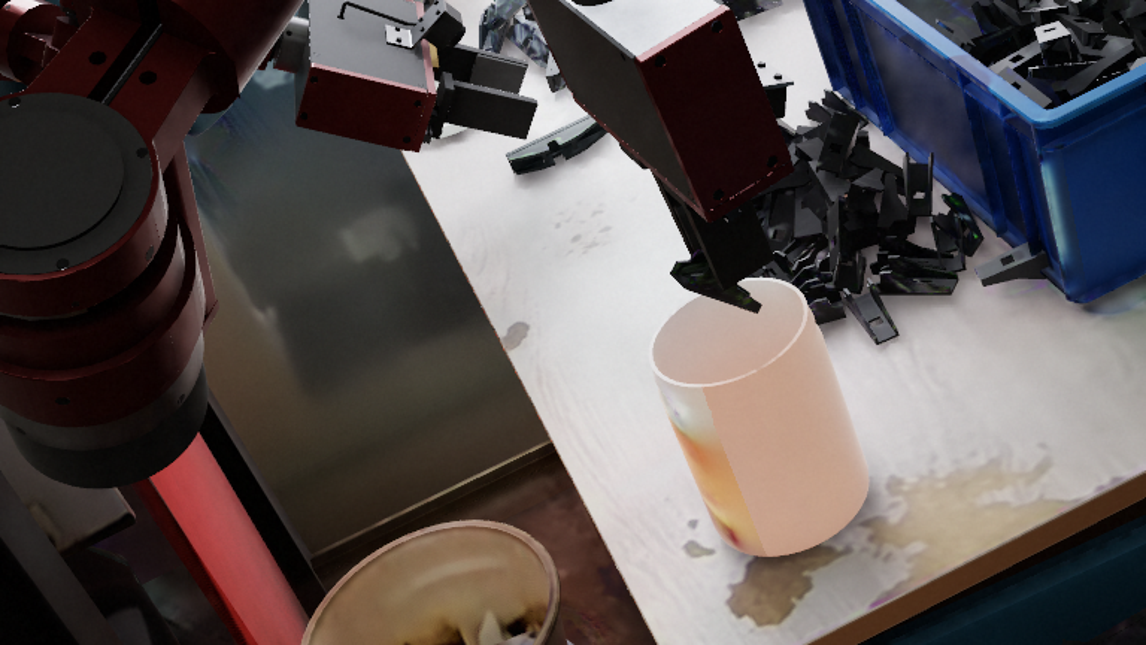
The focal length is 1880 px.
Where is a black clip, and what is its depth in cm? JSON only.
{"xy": [896, 214], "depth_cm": 109.2}
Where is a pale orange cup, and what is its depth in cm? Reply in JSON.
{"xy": [748, 384], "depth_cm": 87.8}
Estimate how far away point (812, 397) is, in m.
0.898
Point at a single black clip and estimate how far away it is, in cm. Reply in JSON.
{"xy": [694, 281], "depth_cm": 87.6}
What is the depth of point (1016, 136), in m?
0.986
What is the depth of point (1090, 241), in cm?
98.8
